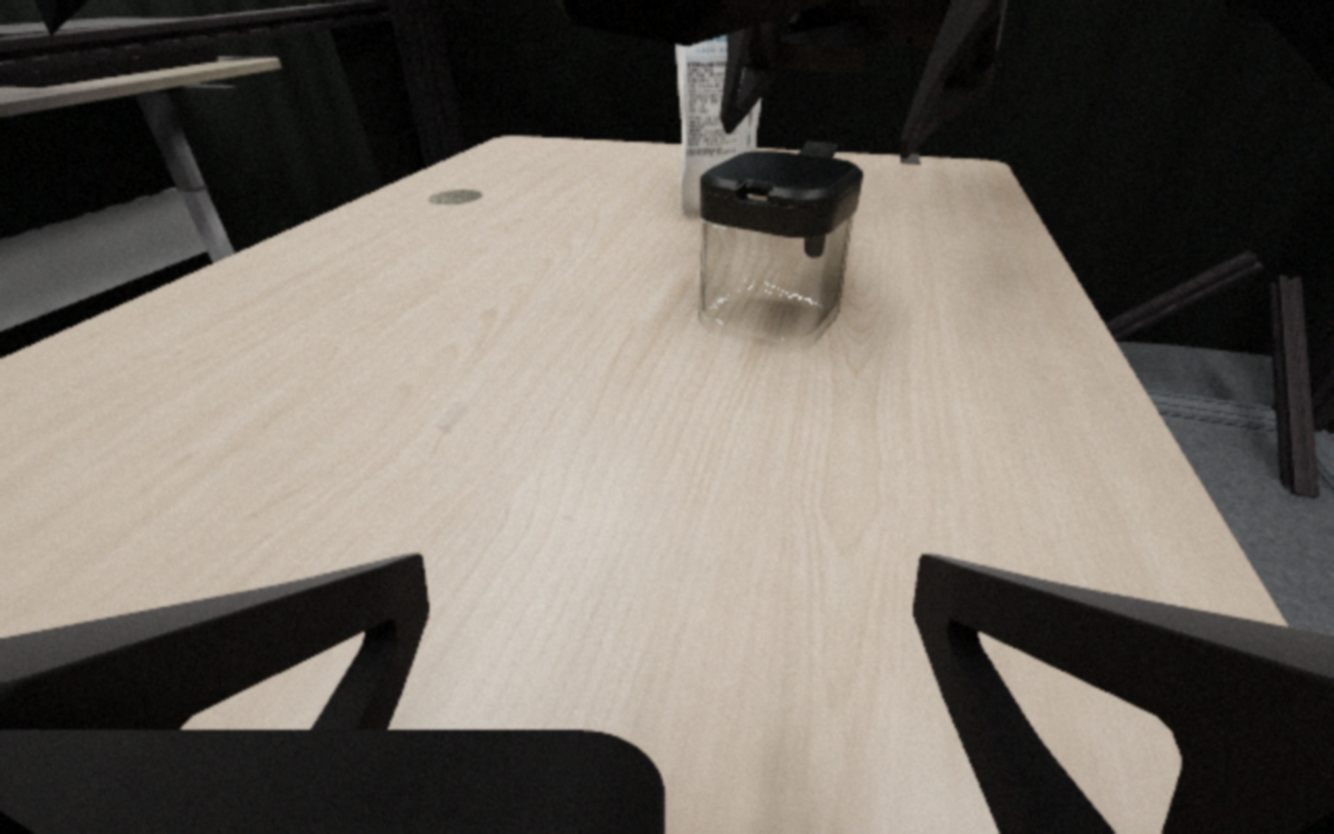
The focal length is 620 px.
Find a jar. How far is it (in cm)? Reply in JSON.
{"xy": [745, 207], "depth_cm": 30.4}
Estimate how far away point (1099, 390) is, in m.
0.308
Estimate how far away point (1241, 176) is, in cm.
138.1
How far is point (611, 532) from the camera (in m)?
0.235
